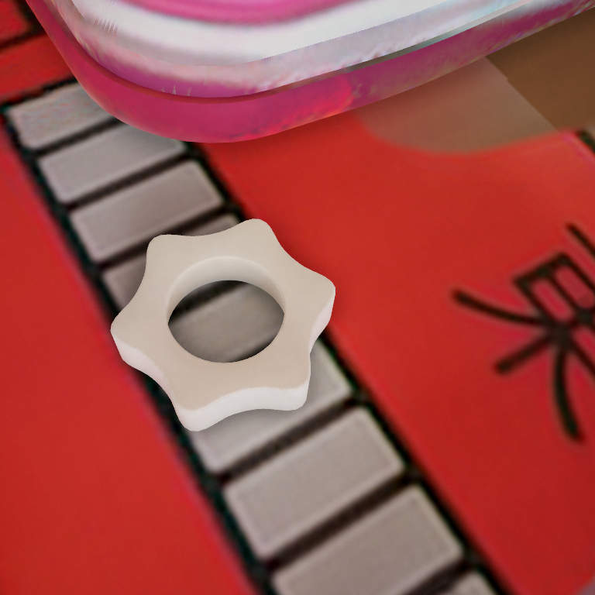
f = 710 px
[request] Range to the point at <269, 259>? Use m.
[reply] 0.187
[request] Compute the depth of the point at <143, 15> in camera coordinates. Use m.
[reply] 0.195
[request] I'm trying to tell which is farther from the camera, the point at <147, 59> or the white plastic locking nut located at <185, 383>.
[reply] point at <147, 59>
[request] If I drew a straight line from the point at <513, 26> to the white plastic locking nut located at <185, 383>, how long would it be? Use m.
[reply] 0.162
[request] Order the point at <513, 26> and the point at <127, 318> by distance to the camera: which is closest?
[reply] point at <127, 318>
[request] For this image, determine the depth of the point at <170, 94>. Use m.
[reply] 0.201
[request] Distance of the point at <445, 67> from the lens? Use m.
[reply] 0.232
